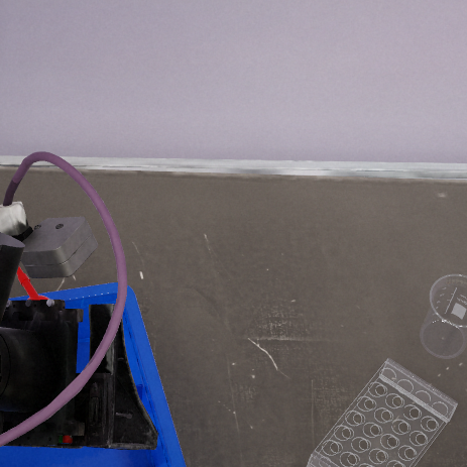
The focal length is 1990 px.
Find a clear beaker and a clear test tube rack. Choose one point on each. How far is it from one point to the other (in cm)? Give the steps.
Clear beaker: pixel (458, 310), depth ≈ 186.1 cm
Clear test tube rack: pixel (392, 378), depth ≈ 182.1 cm
Offset in the image plane ≈ 8.7 cm
Depth offset = 186.1 - 182.1 = 4.0 cm
Straight-line distance = sqrt(offset in the image plane^2 + depth offset^2) = sqrt(8.7^2 + 4.0^2) = 9.6 cm
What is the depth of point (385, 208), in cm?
194.3
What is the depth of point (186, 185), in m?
1.915
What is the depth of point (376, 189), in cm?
195.5
